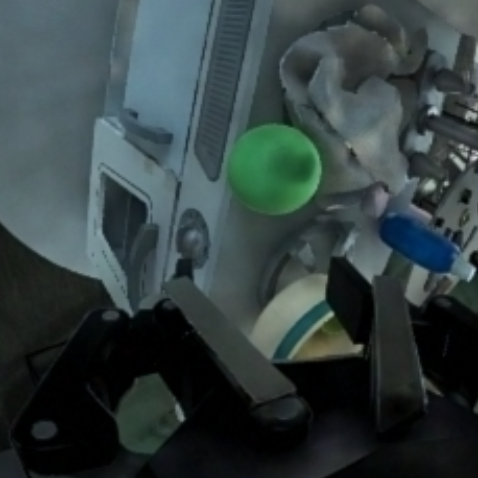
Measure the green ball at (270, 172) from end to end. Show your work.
Physical span ≈ 6.4 cm
Edge pixels: (241, 202), (306, 137)
Apparent span = √((306 - 241)² + (202 - 137)²) = 92 px
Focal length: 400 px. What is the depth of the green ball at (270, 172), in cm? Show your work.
Distance from the camera = focal length · physical span / apparent span = 400 · 6.4 / 92 = 27.8 cm
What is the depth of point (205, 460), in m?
0.070
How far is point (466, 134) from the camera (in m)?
0.335
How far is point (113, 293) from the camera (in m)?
0.611
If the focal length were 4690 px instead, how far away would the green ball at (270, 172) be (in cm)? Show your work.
Distance from the camera = focal length · physical span / apparent span = 4690 · 6.4 / 92 = 326.3 cm
